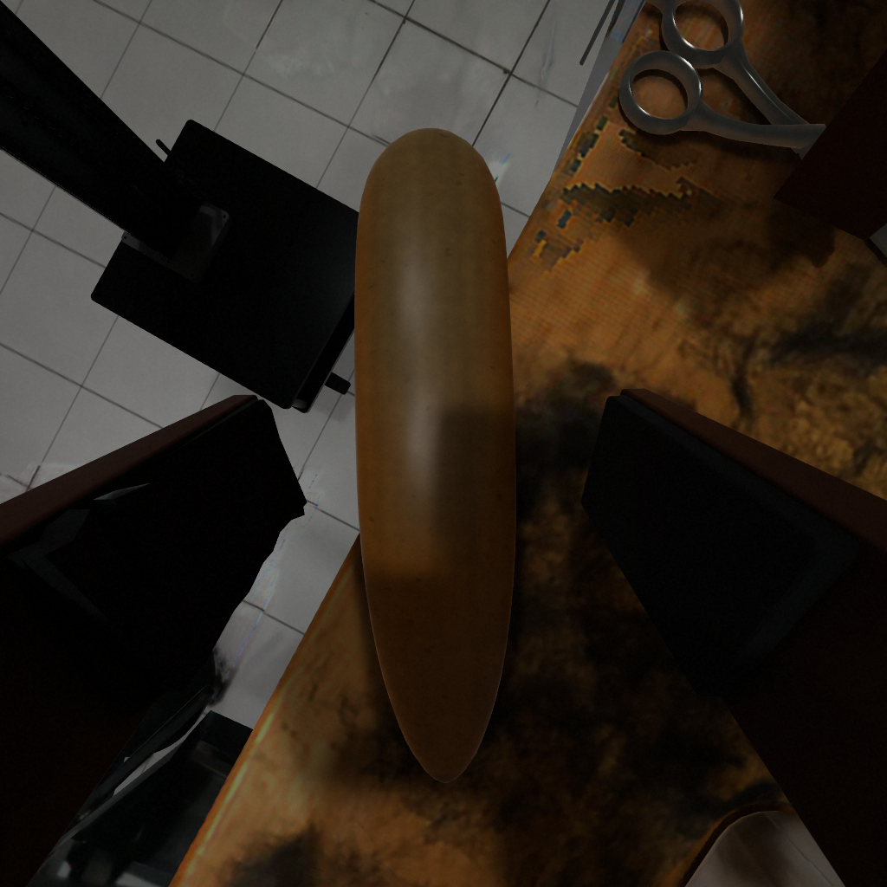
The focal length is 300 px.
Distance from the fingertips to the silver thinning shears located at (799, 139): 5.9 inches.
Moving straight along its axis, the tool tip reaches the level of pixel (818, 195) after 2.2 inches.
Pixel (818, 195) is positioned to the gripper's right.
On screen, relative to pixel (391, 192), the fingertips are lower.
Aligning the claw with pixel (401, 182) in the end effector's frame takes 0.3 inches left and 1.9 inches up.
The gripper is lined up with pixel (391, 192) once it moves 0.4 inches left and 1.9 inches up.
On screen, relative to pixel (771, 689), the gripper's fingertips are higher.
